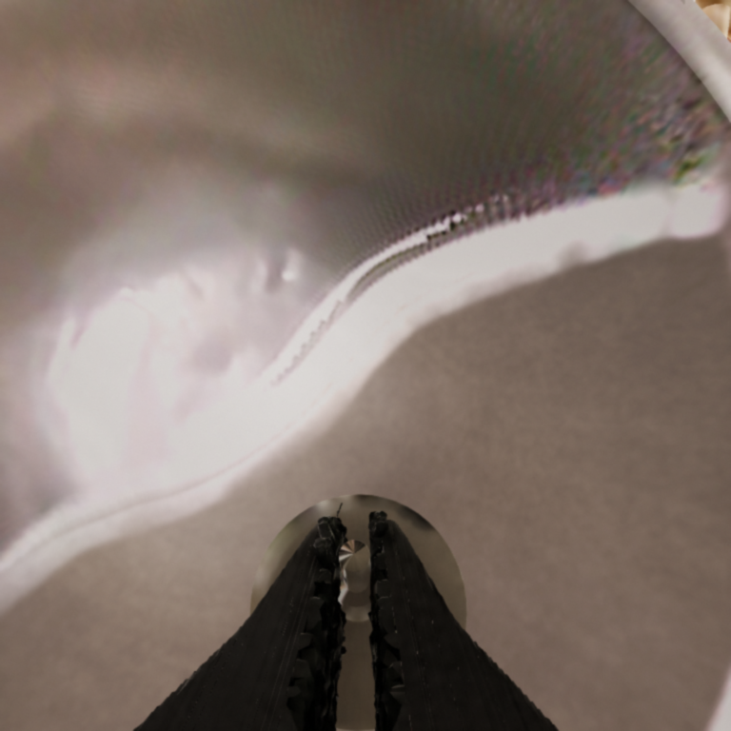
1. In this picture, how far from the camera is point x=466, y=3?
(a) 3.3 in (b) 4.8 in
(b) 4.8 in
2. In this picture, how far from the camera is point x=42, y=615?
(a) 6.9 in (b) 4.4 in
(a) 6.9 in
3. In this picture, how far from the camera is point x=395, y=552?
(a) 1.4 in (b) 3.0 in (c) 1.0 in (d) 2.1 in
(b) 3.0 in
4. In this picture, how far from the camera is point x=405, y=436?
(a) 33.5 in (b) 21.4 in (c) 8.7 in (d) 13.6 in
(c) 8.7 in
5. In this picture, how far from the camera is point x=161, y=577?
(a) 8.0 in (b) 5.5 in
(a) 8.0 in
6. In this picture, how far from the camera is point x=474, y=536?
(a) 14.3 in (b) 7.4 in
(b) 7.4 in
